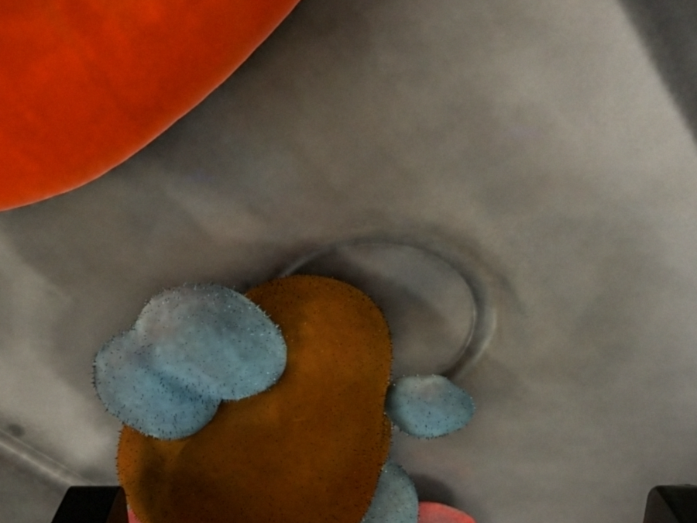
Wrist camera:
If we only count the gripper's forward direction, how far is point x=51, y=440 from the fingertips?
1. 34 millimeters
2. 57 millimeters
1.
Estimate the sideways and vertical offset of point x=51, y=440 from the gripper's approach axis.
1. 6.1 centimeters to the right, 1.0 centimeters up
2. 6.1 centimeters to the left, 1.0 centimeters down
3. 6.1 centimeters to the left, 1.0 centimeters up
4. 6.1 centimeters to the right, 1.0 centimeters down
2.
